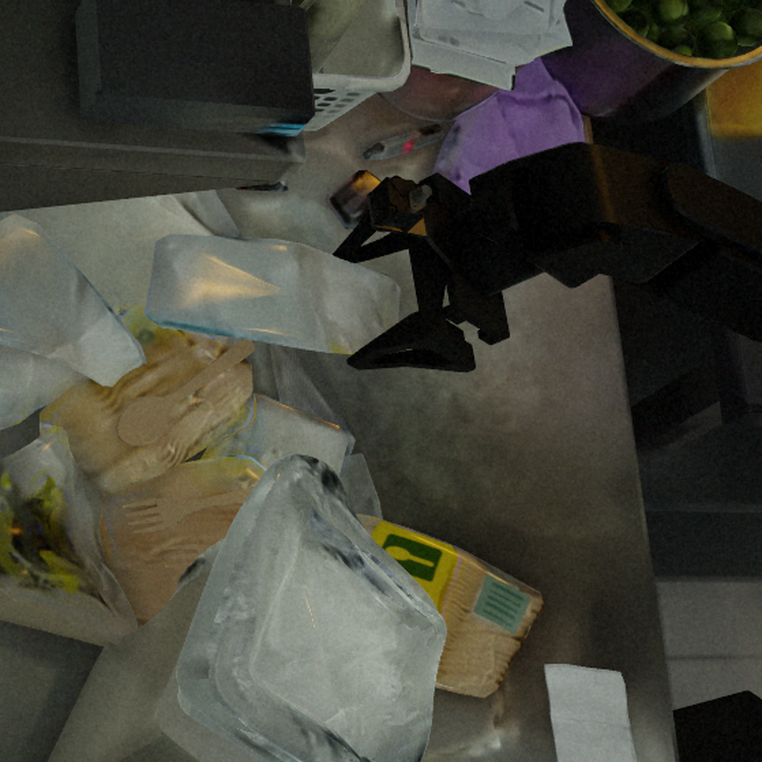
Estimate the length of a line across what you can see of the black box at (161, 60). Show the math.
Actual size ≈ 12.2 cm
Opposite edges: (77, 54), (311, 71)
Size in pixels = √((311 - 77)² + (71 - 54)²) = 235 px
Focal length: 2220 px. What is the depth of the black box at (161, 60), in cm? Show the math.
Distance = focal length · actual size / size in pixels = 2220 · 12.2 / 235 = 115.3 cm
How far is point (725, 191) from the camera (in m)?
1.405
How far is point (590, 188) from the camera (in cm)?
136.2
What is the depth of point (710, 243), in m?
1.402
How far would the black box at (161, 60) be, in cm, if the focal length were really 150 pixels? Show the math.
Distance = focal length · actual size / size in pixels = 150 · 12.2 / 235 = 7.8 cm
